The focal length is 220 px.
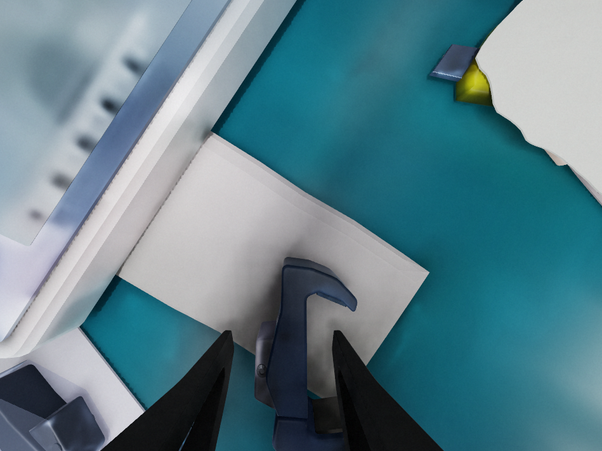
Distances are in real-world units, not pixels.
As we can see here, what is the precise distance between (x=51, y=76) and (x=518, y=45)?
0.659 ft

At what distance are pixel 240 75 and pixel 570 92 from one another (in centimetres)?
16.4

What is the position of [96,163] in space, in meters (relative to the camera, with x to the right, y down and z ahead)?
(-0.078, -0.023, 0.082)

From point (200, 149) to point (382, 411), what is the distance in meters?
0.13

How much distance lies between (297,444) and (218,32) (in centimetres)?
17.6

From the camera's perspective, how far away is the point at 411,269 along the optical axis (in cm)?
12.5

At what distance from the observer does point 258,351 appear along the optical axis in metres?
0.10

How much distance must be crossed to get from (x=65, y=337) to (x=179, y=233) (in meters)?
0.09

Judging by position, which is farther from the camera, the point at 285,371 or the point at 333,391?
the point at 333,391

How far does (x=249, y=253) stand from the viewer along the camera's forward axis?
11.9 centimetres

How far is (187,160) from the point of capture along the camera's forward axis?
0.372 ft

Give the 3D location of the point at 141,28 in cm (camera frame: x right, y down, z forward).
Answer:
(-5.8, -7.1, 8.0)

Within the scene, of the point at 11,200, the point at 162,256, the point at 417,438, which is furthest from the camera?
the point at 162,256

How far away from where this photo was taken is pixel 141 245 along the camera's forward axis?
0.12 m

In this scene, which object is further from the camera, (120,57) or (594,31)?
(594,31)

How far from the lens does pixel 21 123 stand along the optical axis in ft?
0.24

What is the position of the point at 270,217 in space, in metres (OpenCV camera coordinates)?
(-0.017, -0.004, 0.119)

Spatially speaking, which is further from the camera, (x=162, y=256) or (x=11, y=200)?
(x=162, y=256)

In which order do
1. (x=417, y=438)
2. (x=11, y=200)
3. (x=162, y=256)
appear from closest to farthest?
(x=417, y=438), (x=11, y=200), (x=162, y=256)

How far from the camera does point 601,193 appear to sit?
13.1 centimetres

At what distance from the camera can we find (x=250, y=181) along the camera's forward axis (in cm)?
11.9

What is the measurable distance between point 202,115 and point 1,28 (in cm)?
6.1

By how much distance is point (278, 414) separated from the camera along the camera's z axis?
9.7 centimetres
